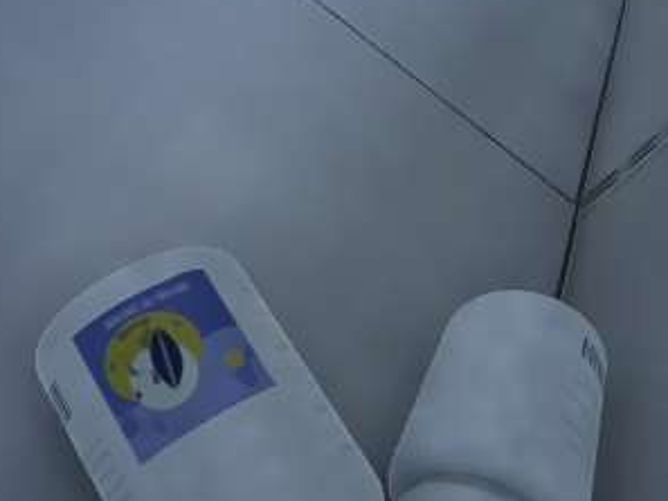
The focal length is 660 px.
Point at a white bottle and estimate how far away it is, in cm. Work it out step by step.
Location: (545, 356)
Edge pixels: (423, 384), (597, 446)
Span in the image = √((597 − 423)² + (446 − 384)²) = 185 px
True span ≈ 4.6 cm
Distance = focal length × true span ÷ span in the image = 660 × 4.6 ÷ 185 = 16.4 cm
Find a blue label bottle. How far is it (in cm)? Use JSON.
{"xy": [199, 416], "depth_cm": 11.7}
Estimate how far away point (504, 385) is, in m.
0.163
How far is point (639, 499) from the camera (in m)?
0.156
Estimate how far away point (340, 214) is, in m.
0.244
